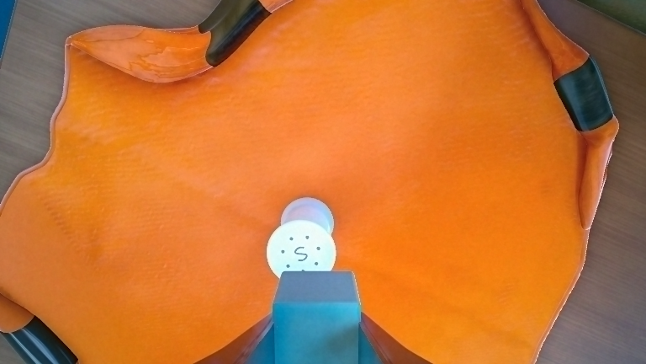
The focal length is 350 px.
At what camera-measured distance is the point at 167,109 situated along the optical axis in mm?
186

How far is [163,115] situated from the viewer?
18.6 cm

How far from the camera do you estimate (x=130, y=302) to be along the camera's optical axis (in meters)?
0.20

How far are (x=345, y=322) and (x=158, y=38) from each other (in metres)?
0.16

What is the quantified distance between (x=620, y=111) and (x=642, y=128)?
0.02 meters

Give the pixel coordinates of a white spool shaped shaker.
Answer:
(304,238)

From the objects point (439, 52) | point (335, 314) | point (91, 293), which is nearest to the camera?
point (335, 314)

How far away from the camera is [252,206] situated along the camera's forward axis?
0.19 metres

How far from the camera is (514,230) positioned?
0.639ft

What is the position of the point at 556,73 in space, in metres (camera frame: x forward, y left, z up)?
(0.180, -0.121, 0.056)

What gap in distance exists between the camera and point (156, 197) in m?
0.19

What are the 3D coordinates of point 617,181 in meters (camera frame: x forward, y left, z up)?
(0.193, -0.164, 0.000)

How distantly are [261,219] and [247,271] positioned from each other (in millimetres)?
33

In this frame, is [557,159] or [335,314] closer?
[335,314]

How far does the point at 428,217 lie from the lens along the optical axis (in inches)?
7.62

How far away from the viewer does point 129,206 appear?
0.636 feet

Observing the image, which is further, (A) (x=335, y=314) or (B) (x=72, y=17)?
(B) (x=72, y=17)
